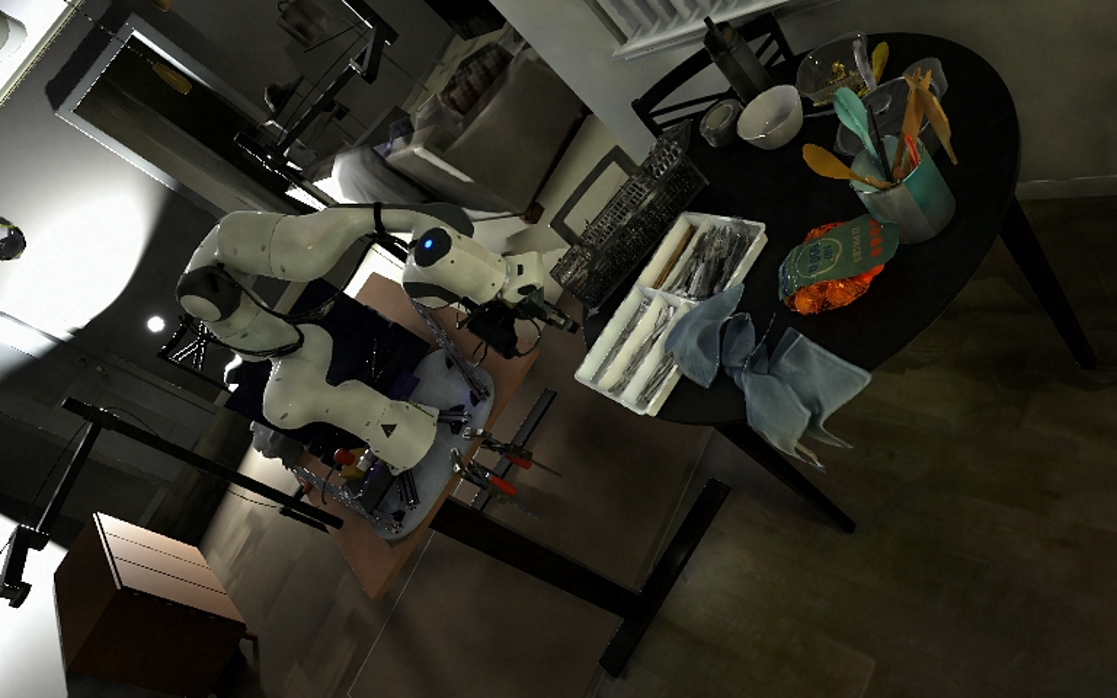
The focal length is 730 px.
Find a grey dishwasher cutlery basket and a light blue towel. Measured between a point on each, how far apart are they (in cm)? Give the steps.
Grey dishwasher cutlery basket: at (636, 170), depth ≈ 184.5 cm
Light blue towel: at (796, 367), depth ≈ 138.6 cm
Offset across the image ≈ 54.9 cm
Depth offset = 184.5 − 138.6 = 45.9 cm
Straight-line distance = √(offset across the image² + depth offset²) = √(54.9² + 45.9²) = 71.6 cm
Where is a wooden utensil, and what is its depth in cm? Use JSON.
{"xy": [912, 121], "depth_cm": 123.2}
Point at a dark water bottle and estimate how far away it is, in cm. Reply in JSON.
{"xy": [730, 60], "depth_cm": 176.1}
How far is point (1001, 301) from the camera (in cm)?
196.7
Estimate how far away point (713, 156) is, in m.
1.93
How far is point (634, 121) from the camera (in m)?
2.66
